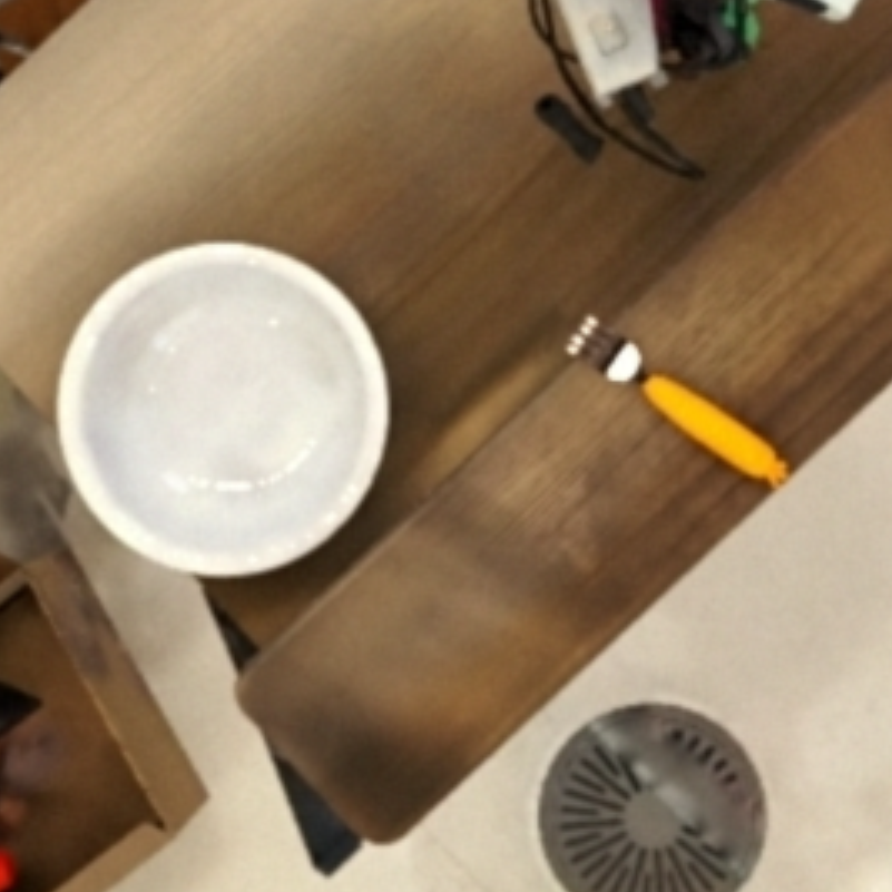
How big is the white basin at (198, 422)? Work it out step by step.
Real size ≈ 21.0 cm
Edge pixels: (56, 409), (387, 409)
Size in pixels = 387 − 56 = 331 px
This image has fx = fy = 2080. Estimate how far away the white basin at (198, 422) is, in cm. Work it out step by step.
Depth = focal length × real size ÷ size in pixels = 2080 × 21.0 ÷ 331 = 132.0 cm
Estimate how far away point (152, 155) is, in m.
1.390
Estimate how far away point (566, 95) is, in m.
1.384
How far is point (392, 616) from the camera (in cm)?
125.7
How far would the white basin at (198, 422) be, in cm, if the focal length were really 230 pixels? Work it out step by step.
Depth = focal length × real size ÷ size in pixels = 230 × 21.0 ÷ 331 = 14.6 cm
